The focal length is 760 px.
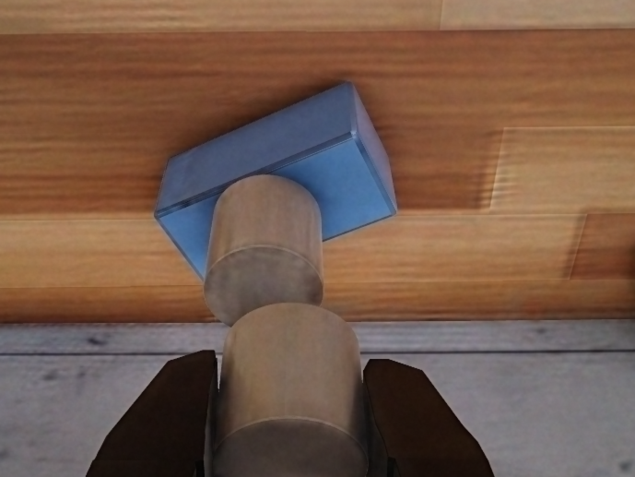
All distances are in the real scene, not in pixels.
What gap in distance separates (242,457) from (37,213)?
13.1 cm

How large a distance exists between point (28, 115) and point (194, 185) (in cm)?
5.5

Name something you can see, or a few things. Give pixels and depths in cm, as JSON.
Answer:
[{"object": "blue block", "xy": [319, 137], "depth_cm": 19.2}]

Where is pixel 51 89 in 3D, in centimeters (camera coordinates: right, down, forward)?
(-7.4, -4.1, 20.9)

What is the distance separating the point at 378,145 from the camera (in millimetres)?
212

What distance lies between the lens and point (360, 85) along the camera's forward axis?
0.210 meters

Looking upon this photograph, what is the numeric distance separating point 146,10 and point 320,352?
105mm

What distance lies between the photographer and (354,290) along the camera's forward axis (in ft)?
0.846

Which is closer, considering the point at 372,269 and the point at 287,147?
the point at 287,147

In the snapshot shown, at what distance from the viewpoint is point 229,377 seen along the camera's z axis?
0.480 feet

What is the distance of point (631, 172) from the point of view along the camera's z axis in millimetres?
230

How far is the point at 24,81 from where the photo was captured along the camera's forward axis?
0.207 meters

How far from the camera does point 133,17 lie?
19.7cm

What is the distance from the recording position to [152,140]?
220mm

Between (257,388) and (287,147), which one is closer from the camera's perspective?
(257,388)

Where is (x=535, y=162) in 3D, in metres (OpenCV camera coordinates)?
(0.065, -0.023, 0.227)

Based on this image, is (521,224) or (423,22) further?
(521,224)

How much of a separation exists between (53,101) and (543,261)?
0.160 metres
